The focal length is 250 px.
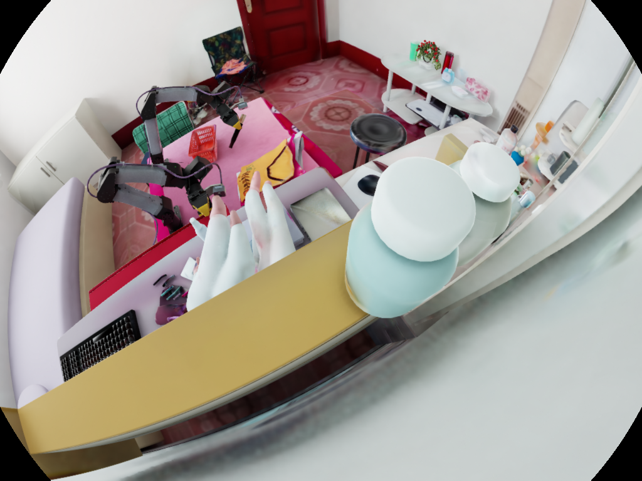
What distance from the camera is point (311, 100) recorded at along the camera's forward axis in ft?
6.91

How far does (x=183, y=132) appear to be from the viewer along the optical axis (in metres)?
1.88

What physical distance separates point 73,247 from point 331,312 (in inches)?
71.15

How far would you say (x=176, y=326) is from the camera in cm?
21.2

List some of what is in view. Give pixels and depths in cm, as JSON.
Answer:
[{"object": "red plastic basket", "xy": [211, 150], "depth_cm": 100.0}]

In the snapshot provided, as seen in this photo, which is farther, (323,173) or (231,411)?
(231,411)

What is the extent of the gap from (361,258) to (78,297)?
166.8cm

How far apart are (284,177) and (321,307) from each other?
68.7cm

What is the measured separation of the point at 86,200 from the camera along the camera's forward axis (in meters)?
1.33

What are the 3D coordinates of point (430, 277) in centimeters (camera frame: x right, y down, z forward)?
(6.4, 2.1, 13.5)

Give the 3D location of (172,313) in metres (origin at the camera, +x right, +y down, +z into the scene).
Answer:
(-0.363, 0.178, 0.516)

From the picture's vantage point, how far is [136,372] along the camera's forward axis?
18.8 centimetres

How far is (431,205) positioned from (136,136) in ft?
7.98

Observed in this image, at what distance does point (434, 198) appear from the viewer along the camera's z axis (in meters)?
0.12

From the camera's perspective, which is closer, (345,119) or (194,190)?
(194,190)

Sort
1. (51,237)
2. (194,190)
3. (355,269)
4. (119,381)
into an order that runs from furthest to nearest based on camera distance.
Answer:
(51,237) → (194,190) → (119,381) → (355,269)

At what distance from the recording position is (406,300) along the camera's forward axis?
144mm

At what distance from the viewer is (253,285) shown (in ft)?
0.76
